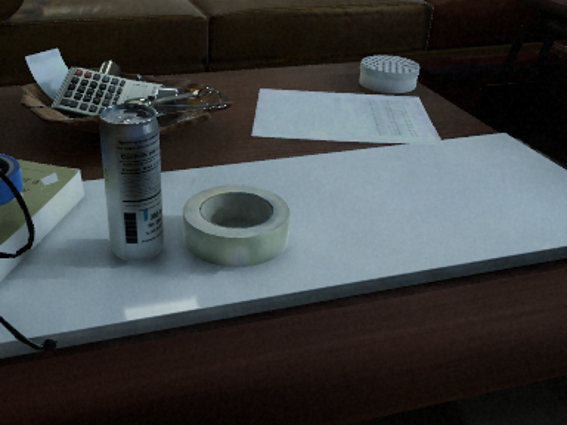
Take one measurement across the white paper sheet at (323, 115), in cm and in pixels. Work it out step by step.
True size: about 28.0 cm
Edge pixels: (255, 112), (430, 121)
Size in the image = sqrt((430 - 255)^2 + (121 - 112)^2) = 175 px
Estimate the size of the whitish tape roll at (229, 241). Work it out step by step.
True size: about 11.2 cm
Edge pixels: (183, 225), (289, 225)
Size in the image = 289 - 183 = 106 px
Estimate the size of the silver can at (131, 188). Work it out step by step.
True size: about 16.1 cm
Edge pixels: (127, 103), (135, 261)
Size in the image = sqrt((135 - 127)^2 + (261 - 103)^2) = 158 px
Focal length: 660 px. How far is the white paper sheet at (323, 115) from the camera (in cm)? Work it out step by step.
Distance from the camera = focal length * true size / size in the image = 660 * 28.0 / 175 = 105.6 cm
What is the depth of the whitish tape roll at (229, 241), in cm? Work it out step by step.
Distance from the camera = focal length * true size / size in the image = 660 * 11.2 / 106 = 69.7 cm
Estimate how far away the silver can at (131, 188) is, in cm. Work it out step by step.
Distance from the camera = focal length * true size / size in the image = 660 * 16.1 / 158 = 67.3 cm
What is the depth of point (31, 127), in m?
1.002
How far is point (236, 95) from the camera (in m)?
1.148
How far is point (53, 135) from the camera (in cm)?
98.0
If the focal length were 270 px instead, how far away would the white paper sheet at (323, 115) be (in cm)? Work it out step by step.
Distance from the camera = focal length * true size / size in the image = 270 * 28.0 / 175 = 43.2 cm
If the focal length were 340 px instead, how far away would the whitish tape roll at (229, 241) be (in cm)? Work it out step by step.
Distance from the camera = focal length * true size / size in the image = 340 * 11.2 / 106 = 35.9 cm
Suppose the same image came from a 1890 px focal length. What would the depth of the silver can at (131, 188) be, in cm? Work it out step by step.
Distance from the camera = focal length * true size / size in the image = 1890 * 16.1 / 158 = 192.6 cm
